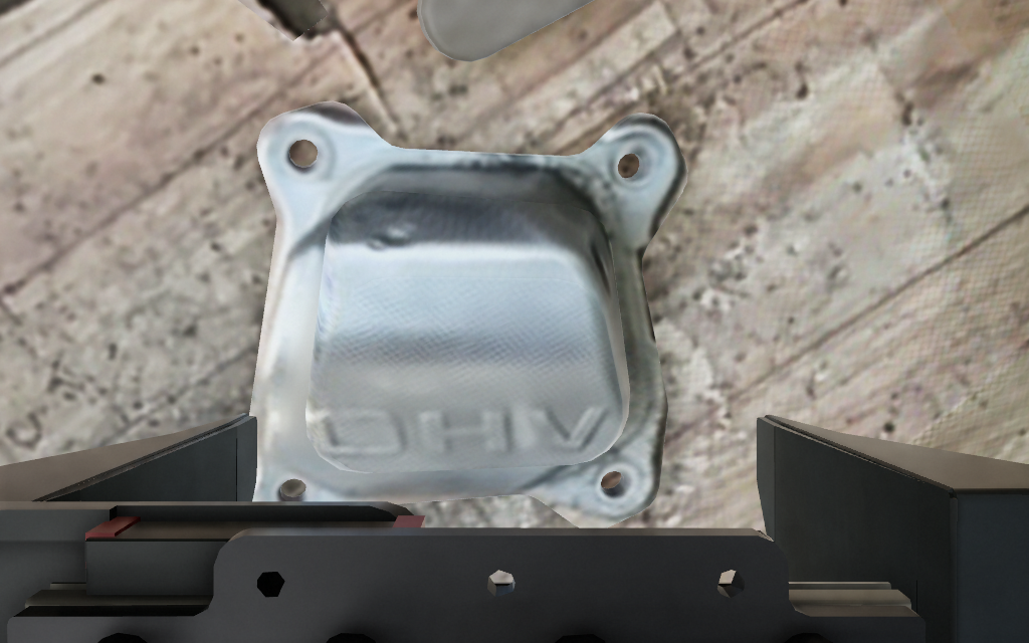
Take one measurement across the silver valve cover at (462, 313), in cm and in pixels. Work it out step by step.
True size ~ 9.2 cm
Edge pixels: (265, 306), (652, 321)
Size in pixels = sqrt((652 - 265)**2 + (321 - 306)**2) = 387 px
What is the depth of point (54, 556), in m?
0.109
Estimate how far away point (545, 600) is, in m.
0.096
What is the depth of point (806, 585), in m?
0.105
